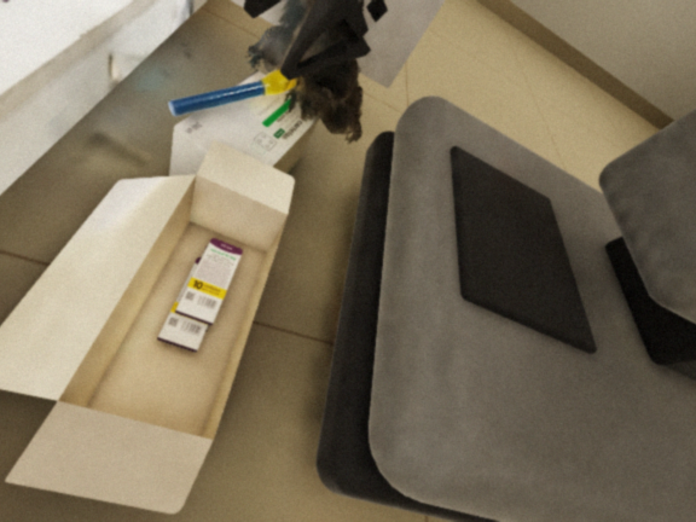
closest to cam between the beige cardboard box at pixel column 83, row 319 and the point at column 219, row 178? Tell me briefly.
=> The beige cardboard box at pixel column 83, row 319.
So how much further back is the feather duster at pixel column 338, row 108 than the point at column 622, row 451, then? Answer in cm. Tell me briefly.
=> Something like 16.1 centimetres.
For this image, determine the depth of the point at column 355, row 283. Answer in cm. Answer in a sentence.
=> I'd estimate 36.1 centimetres.
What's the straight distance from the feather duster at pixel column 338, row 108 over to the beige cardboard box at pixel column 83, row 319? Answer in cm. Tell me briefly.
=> Somewhere around 37.5 centimetres.
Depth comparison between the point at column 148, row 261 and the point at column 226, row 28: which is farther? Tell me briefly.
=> The point at column 226, row 28, I'd say.
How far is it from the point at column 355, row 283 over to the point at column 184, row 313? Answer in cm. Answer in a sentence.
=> I'd say 18.6 centimetres.
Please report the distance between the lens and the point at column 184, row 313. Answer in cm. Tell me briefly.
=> Close to 32.5 centimetres.
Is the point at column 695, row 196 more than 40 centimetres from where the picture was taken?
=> no
